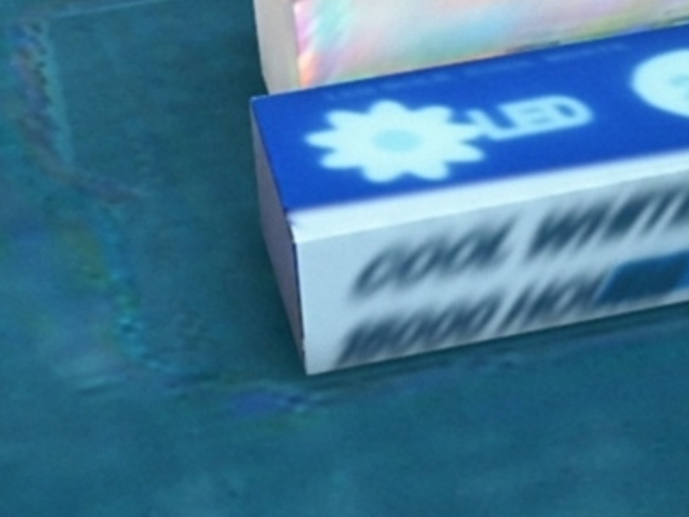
Q: Distance of pixel (167, 305) relative to pixel (329, 143)? Answer in cm. No need to be exact. Number only.
A: 6
Q: If I'm looking through this camera, how far away is pixel (449, 0)? Answer in cm. No need to be exact. Number only.
A: 45
Q: How much distance separates the camera from pixel (632, 162)? Answer in cm. No need to be exact. Number only.
A: 43
Q: Along the viewing direction, how far away is pixel (438, 427)? Answer in cm. No need to be exact. Number only.
A: 42
Q: What's the camera's distance to pixel (329, 143)? Answer in cm. No need to be exact. Number only.
A: 44
Q: How far is pixel (167, 305) from where the picture was taken? Answer in cm. No need to be exact. Number only.
A: 46
